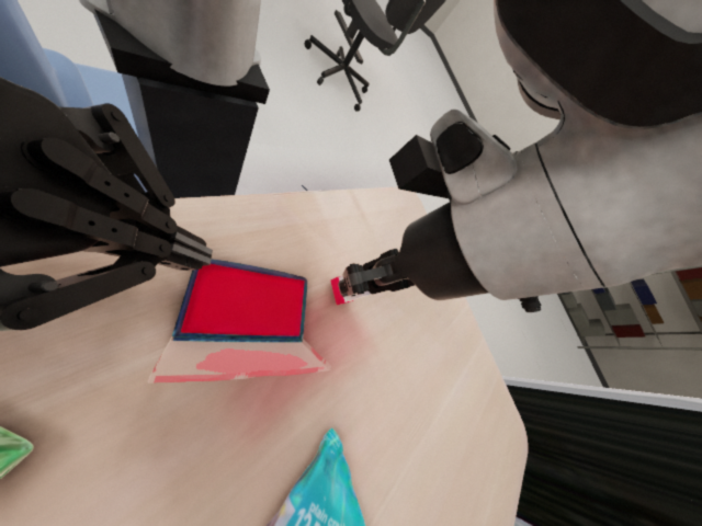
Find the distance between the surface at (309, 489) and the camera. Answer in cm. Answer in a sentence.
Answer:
Its depth is about 19.9 centimetres.
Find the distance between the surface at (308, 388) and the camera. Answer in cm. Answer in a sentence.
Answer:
Its depth is about 24.8 centimetres.
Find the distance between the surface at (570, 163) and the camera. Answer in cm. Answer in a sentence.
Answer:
Its depth is about 8.9 centimetres.
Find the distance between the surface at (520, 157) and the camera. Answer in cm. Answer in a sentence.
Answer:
Its depth is about 11.1 centimetres.
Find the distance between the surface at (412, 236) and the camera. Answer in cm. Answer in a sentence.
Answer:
Its depth is about 16.1 centimetres.
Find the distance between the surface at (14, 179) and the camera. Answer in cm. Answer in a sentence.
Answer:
Its depth is about 8.4 centimetres.
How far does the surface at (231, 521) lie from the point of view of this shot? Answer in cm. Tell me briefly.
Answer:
Estimated at 17.9 centimetres.
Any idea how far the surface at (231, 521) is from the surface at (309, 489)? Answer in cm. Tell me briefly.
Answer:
Best guess: 6.7 centimetres.
